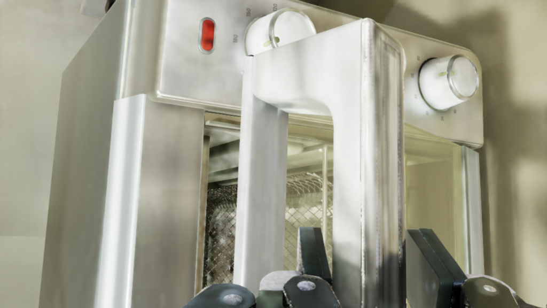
Looking at this photo, is the spot at (116, 118) or the spot at (251, 222) farther from where the picture was taken? Tell me briefly. The spot at (116, 118), I'd say.
How far is the spot at (378, 83) located from the spot at (422, 246)? No need to be exact. Tell me briefly. approx 0.05 meters
farther from camera: the spot at (280, 191) or the spot at (118, 193)? Answer in a sentence. It's the spot at (118, 193).
How much distance separates the camera from the spot at (13, 90)? No need to be exact. Answer in a sentence. Its depth is about 0.58 meters.
From where this photo was taken, how far away is the spot at (422, 246)? No need to be exact. Answer in a sentence. It's roughly 0.15 meters from the lens.
Find the distance between the spot at (378, 83) and the camera. No need to be exact. Tell me briefly. 0.15 meters or so.
